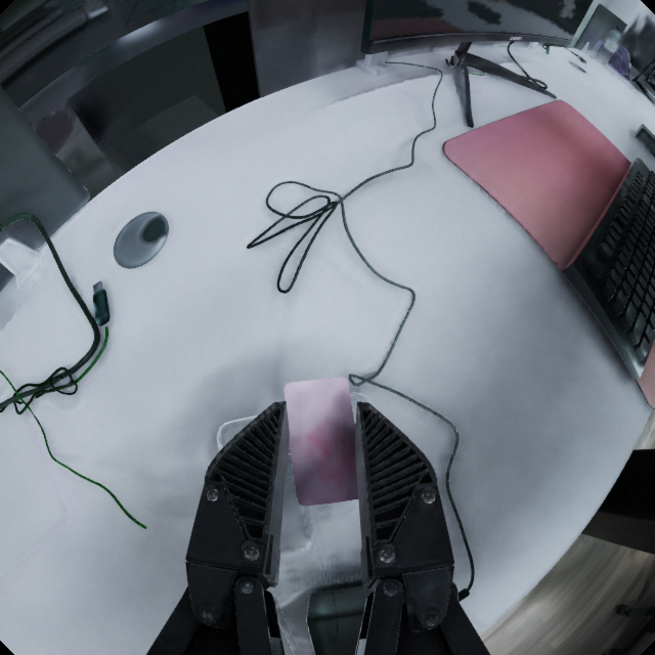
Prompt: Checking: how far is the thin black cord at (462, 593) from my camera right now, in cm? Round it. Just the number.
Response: 14

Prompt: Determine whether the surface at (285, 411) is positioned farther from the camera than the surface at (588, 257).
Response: no

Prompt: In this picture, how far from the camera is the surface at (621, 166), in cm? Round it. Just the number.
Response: 32

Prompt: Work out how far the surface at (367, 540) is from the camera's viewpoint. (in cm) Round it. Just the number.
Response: 8

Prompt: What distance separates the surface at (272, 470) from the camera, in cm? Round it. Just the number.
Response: 10

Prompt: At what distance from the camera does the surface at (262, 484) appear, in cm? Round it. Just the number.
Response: 9

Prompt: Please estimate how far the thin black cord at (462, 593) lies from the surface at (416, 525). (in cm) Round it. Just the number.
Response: 14

